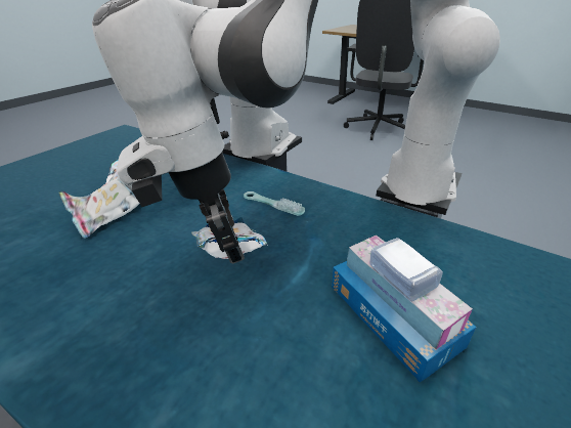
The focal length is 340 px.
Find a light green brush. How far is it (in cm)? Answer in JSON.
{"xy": [289, 208], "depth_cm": 77.2}
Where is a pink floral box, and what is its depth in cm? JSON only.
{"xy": [433, 313], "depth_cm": 43.8}
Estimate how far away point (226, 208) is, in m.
0.49
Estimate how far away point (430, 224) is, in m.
0.75
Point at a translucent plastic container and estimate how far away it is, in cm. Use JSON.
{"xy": [411, 283], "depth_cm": 43.7}
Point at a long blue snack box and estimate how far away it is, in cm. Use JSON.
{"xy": [432, 359], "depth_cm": 43.4}
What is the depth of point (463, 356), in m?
0.49
